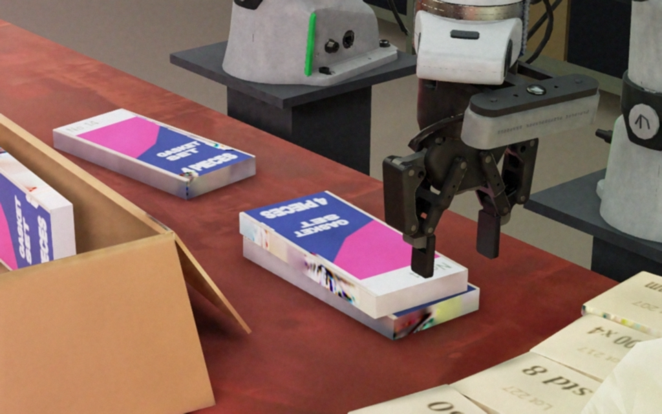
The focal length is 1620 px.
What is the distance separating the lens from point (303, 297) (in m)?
1.421

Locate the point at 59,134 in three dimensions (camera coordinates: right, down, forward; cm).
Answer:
(-29.1, -7.7, 174.1)

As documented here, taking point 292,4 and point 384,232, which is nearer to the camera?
point 384,232

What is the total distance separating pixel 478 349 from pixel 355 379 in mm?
114

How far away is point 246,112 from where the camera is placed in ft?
6.695

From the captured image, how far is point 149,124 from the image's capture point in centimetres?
176.5

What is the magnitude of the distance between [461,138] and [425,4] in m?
0.108

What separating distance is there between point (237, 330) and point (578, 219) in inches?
15.37

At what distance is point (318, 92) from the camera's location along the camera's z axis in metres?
1.921

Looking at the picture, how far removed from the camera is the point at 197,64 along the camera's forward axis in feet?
6.581

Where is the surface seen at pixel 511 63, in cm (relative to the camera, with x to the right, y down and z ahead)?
(13.4, -10.7, 121.1)

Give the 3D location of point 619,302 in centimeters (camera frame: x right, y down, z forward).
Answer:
(21.2, 7.0, 119.3)

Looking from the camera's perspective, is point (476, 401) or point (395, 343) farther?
point (395, 343)

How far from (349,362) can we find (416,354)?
57 millimetres

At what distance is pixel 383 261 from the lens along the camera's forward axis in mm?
1391

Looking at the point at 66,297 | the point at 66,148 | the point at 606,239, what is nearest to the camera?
the point at 66,297

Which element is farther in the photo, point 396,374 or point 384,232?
point 384,232

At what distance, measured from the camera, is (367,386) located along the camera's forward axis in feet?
4.181

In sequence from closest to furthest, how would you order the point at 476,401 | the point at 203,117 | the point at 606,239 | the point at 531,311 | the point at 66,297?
the point at 476,401 < the point at 66,297 < the point at 531,311 < the point at 606,239 < the point at 203,117

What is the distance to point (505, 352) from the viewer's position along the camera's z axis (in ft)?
4.363

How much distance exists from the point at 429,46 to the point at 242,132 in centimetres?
65.0

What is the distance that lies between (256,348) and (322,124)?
71.3 centimetres

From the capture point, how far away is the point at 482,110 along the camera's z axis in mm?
1164
